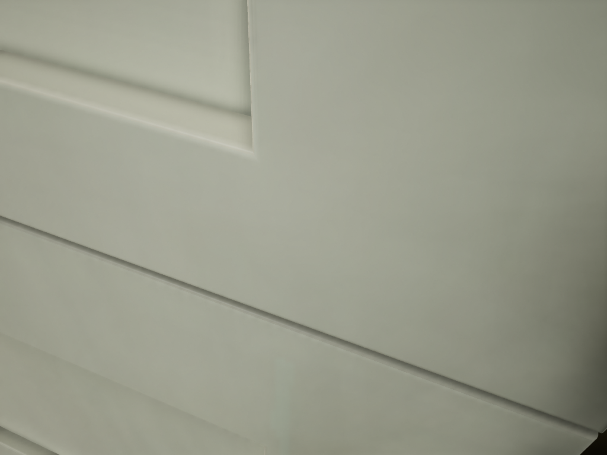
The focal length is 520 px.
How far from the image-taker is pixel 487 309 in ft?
0.264

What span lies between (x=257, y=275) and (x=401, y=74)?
50 mm

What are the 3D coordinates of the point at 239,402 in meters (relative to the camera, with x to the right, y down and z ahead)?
(-0.017, 0.047, 0.139)

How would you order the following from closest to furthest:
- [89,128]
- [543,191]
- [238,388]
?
[543,191] → [89,128] → [238,388]

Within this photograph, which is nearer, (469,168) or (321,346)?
(469,168)

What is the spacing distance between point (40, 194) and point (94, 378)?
4.42 inches

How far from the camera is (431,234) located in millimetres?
75

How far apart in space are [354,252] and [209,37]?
0.039 m

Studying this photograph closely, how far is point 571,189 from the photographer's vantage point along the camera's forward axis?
62mm

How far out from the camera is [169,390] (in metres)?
0.153

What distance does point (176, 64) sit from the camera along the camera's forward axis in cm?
8.3

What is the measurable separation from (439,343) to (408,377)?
0.047ft

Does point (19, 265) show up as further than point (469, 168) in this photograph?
Yes

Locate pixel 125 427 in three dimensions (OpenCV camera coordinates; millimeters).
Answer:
(-76, 86, 224)

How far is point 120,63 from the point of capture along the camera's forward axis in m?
0.087

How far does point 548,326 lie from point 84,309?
11.2 cm

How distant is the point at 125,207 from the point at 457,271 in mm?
62

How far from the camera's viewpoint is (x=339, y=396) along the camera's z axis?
11.6 centimetres

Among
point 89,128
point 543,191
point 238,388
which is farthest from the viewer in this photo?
point 238,388

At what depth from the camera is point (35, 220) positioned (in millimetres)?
116

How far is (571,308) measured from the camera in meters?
0.074

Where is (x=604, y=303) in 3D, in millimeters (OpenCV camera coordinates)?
(41, 10, 71)

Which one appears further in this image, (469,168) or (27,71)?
(27,71)
